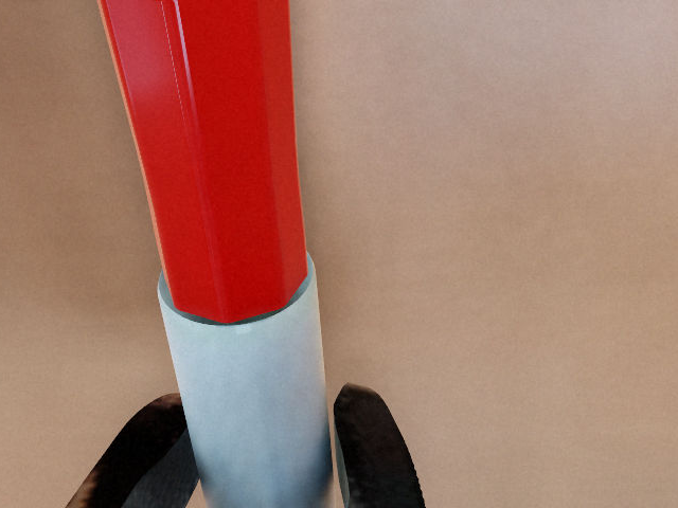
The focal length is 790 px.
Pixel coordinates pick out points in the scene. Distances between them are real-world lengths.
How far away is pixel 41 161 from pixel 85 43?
1.9 centimetres

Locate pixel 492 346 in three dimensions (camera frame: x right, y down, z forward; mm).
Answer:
(24, 15, 123)

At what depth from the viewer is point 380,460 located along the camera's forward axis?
9.3 cm

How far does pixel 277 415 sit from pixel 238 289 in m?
0.02

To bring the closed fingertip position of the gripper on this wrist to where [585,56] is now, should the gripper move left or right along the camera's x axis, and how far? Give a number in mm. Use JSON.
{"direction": "right", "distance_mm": 32}

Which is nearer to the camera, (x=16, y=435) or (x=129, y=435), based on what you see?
(x=129, y=435)

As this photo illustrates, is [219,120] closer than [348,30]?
Yes

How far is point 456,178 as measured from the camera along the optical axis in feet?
0.34

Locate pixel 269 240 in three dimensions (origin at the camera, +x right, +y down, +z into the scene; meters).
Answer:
(-0.007, -0.001, 0.075)

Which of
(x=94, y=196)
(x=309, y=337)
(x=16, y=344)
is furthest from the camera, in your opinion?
(x=16, y=344)

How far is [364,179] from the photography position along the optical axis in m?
0.10

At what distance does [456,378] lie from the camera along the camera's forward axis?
0.421ft

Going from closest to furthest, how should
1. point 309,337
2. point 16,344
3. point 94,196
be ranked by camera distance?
point 309,337 → point 94,196 → point 16,344

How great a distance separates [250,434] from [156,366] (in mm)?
46

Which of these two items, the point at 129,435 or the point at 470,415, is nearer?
the point at 129,435

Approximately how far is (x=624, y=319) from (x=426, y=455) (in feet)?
0.15

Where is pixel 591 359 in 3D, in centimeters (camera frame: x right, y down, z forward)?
(4.0, 1.7, 12.4)

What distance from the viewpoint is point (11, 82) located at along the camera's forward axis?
0.321 feet

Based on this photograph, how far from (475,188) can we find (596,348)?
0.04 meters

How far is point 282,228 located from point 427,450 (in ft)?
0.26

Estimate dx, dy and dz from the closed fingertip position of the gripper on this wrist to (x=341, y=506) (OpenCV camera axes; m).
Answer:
(0.004, 0.030, 0.045)

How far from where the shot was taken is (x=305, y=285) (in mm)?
93

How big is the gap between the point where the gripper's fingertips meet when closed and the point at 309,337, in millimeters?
25

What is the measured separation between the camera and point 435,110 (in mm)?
97

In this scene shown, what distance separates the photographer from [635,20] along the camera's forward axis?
0.289 ft

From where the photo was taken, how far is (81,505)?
8.7 cm

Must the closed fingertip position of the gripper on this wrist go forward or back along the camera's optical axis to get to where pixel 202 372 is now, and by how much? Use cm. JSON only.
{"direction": "back", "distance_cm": 2.5}
